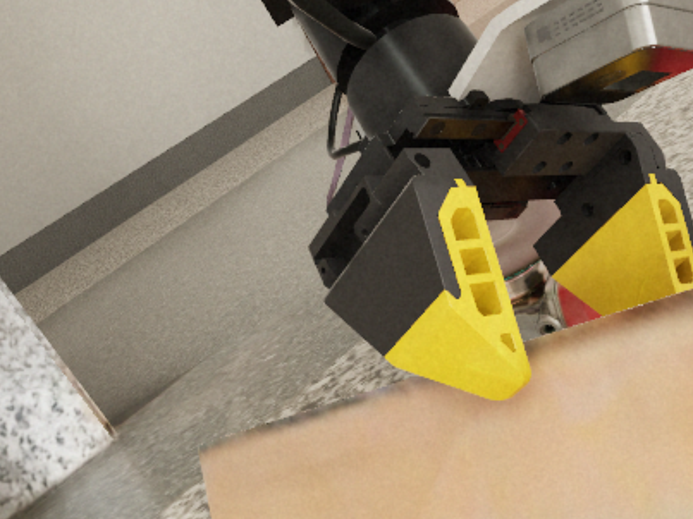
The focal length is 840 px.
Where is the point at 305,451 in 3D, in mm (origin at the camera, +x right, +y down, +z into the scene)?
(-17, 79, 345)

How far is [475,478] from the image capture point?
27.1cm

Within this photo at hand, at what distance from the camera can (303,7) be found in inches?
11.62

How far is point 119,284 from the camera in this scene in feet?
5.790

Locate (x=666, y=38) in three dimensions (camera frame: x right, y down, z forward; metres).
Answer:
(0.089, -0.061, 0.238)

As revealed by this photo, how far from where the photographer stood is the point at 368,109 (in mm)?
326

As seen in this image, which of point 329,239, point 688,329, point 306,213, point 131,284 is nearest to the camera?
point 688,329

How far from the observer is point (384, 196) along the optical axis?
0.865 ft

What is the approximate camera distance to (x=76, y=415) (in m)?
0.874

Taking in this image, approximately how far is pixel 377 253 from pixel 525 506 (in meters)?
0.090

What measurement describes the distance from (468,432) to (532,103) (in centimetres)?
12.0

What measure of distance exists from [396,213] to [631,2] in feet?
0.285

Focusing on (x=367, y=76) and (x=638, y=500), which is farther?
(x=367, y=76)

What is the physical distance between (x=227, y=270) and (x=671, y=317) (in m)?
1.160

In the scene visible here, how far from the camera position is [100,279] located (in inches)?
77.34

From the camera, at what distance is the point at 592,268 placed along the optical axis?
33.9 cm

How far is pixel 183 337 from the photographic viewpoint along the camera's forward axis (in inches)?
44.30

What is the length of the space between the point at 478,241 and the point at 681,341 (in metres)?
0.066

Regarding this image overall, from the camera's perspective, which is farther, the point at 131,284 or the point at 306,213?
the point at 131,284

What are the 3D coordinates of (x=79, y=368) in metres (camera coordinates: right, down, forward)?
(-0.406, 0.167, 1.278)

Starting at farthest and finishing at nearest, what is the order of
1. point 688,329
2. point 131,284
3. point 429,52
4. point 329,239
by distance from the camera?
point 131,284 > point 429,52 > point 329,239 > point 688,329

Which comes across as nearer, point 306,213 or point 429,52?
point 429,52

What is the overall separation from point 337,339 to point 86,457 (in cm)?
30.0
